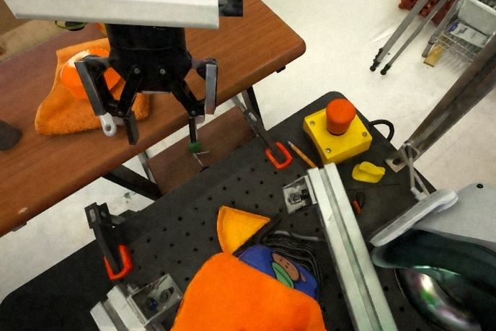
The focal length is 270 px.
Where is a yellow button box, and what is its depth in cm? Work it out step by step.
Location: (337, 138)
Edge pixels: (323, 108), (351, 160)
Span in pixels = sqrt((351 - 323)^2 + (160 - 108)^2) = 59 px
Real span: about 8.8 cm
Distance = focal length * real span / span in pixels = 270 * 8.8 / 59 = 40.3 cm
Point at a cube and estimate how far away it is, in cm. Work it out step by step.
Location: (264, 263)
Edge pixels: (245, 250), (318, 288)
Span in pixels = sqrt((318 - 245)^2 + (288 - 250)^2) = 82 px
Real span: about 7.1 cm
Distance = focal length * real span / span in pixels = 270 * 7.1 / 82 = 23.4 cm
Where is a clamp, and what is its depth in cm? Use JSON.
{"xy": [114, 265], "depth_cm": 34.8}
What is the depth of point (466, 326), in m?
0.287
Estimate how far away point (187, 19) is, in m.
0.191
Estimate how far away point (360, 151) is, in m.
0.386
